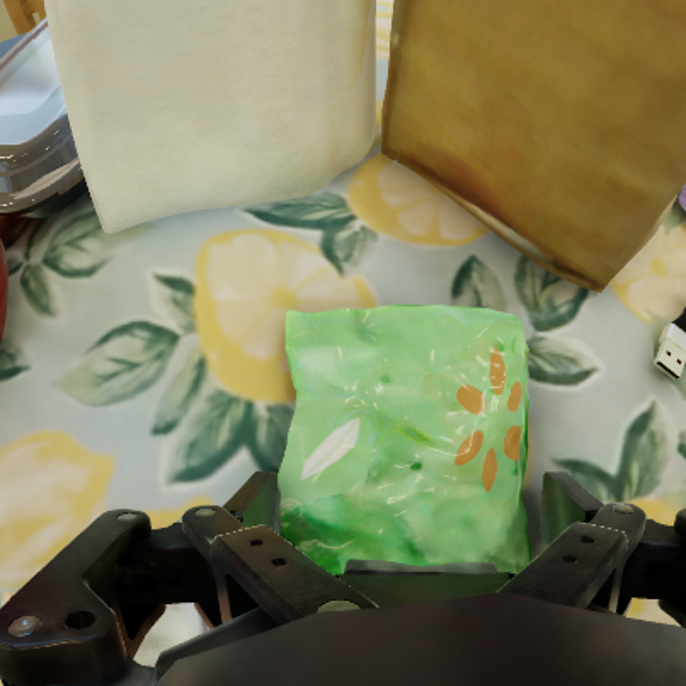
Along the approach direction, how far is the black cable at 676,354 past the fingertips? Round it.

approximately 2 cm

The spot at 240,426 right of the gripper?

no

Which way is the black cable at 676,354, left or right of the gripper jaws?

right

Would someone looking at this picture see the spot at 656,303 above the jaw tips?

yes

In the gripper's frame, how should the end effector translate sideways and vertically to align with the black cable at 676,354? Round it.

11 cm right and 5 cm up

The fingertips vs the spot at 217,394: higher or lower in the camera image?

lower

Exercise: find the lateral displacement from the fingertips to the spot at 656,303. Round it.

11 cm right

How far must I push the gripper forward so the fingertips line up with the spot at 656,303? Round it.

approximately 4 cm

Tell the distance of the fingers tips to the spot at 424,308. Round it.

approximately 6 cm

